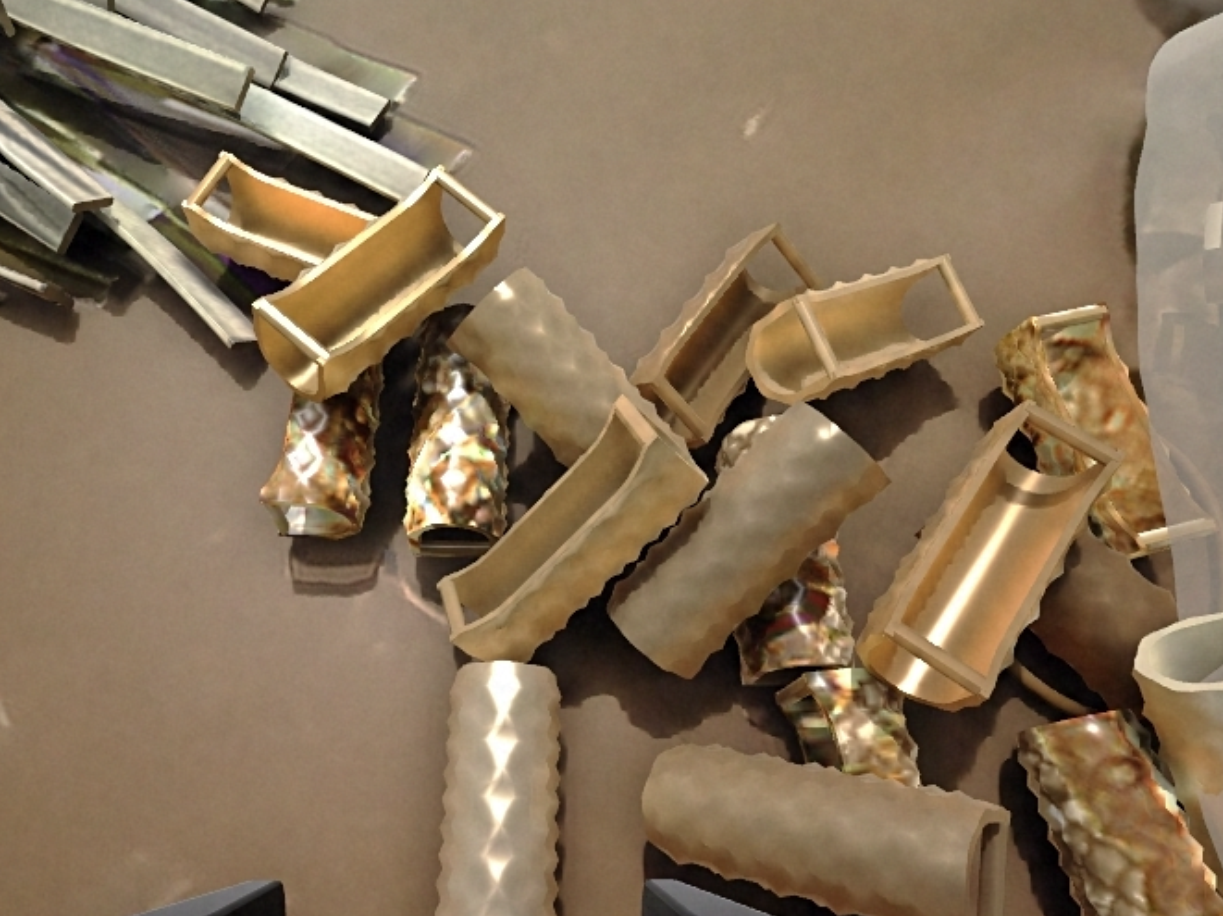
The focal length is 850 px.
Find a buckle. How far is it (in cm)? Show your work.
Pixel: (968, 550)
Endpoints: (907, 697), (1063, 420)
Apparent span = sqrt((1063 - 907)^2 + (697 - 420)^2) = 318 px
True span: about 3.6 cm
Depth = focal length * true span / apparent span = 850 * 3.6 / 318 = 9.6 cm
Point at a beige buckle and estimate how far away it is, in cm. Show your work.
Pixel: (493, 816)
Endpoints: (442, 820), (556, 824)
Apparent span = sqrt((556 - 442)^2 + (824 - 820)^2) = 114 px
True span: about 1.3 cm
Depth = focal length * true span / apparent span = 850 * 1.3 / 114 = 9.7 cm
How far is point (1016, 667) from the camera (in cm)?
11.4
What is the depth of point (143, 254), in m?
0.13
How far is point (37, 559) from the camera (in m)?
0.12
